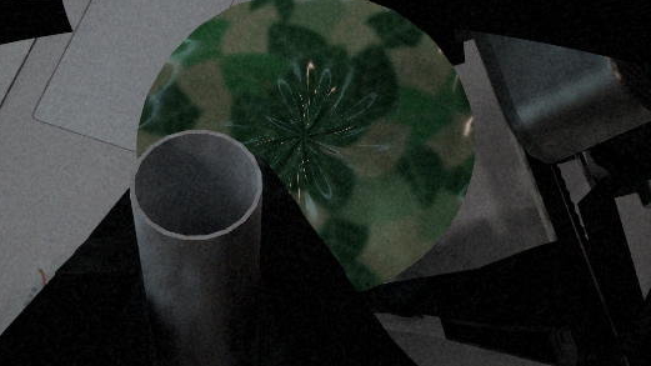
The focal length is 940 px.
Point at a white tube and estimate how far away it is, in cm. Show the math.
Location: (203, 197)
Edge pixels: (148, 312), (257, 312)
Apparent span = 257 - 148 = 109 px
True span ≈ 1.1 cm
Depth = focal length * true span / apparent span = 940 * 1.1 / 109 = 9.5 cm
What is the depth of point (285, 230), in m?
0.100
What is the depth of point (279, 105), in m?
0.265
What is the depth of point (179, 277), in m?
0.083
